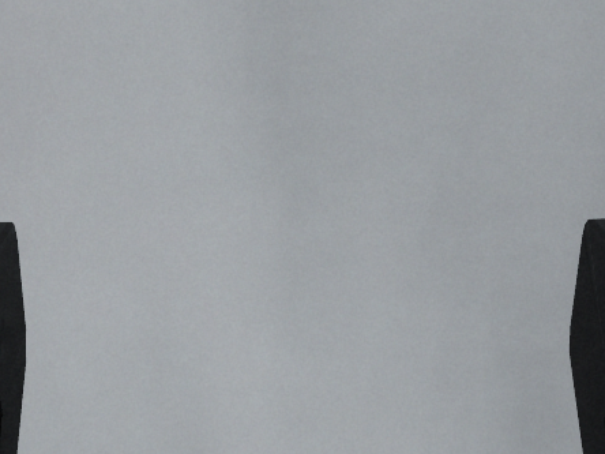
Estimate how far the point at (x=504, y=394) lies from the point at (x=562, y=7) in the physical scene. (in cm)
roughly 7.0 cm
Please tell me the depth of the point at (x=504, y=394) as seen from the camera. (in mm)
roughly 261 mm
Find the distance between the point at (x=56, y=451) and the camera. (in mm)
roughly 267 mm
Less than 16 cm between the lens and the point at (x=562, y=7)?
no
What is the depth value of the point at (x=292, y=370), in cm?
roughly 25.8 cm
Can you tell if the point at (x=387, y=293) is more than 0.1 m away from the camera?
yes
